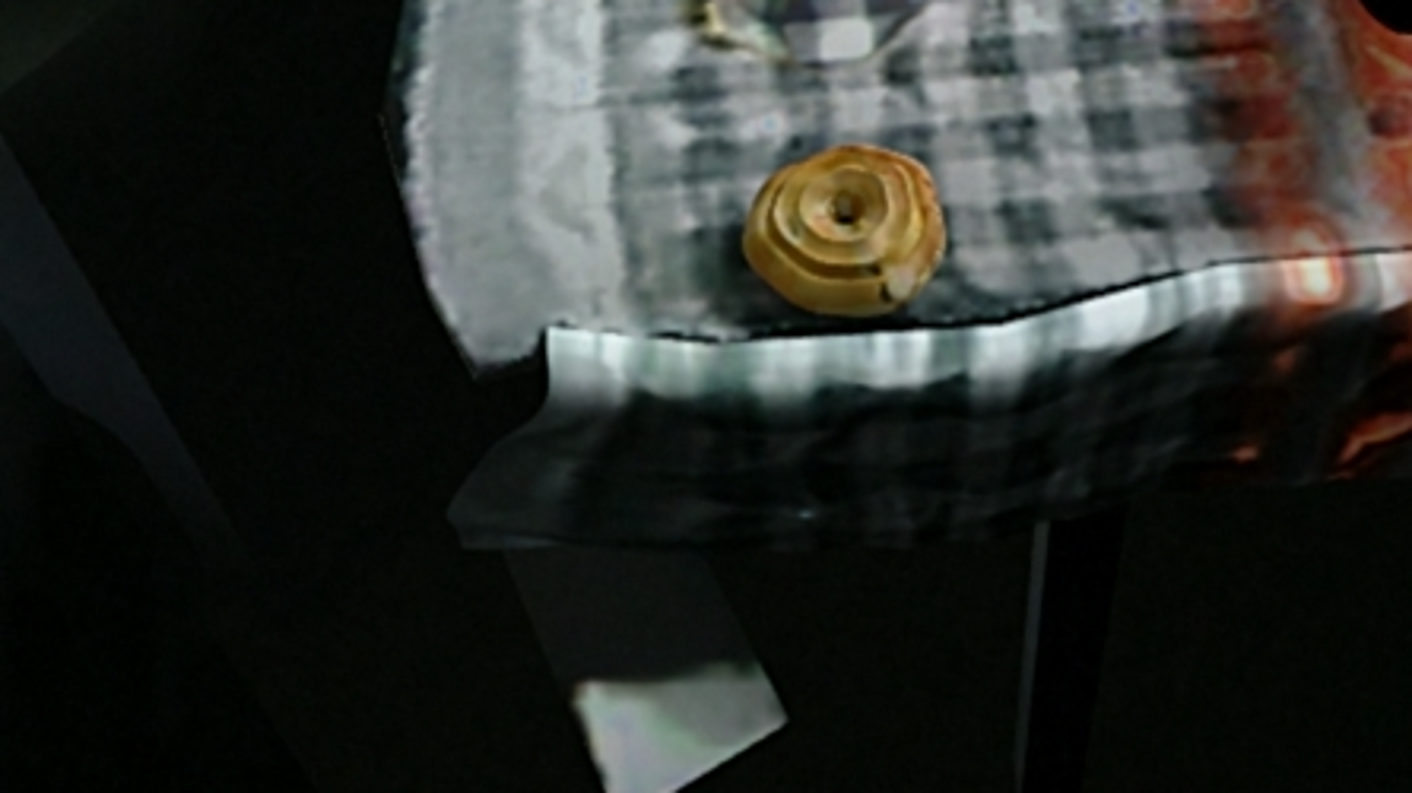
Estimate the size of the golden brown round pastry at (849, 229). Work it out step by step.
Actual size: about 3.9 cm
Edge pixels: (745, 219), (945, 239)
Size in the image = sqrt((945 - 745)^2 + (239 - 219)^2) = 201 px
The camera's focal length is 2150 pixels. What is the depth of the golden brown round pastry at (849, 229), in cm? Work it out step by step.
Distance from the camera = focal length * actual size / size in the image = 2150 * 3.9 / 201 = 41.7 cm
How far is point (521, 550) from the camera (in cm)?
50.6
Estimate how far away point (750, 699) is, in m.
0.503
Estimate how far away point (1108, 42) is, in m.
0.438
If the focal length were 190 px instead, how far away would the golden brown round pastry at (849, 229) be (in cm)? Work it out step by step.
Distance from the camera = focal length * actual size / size in the image = 190 * 3.9 / 201 = 3.7 cm
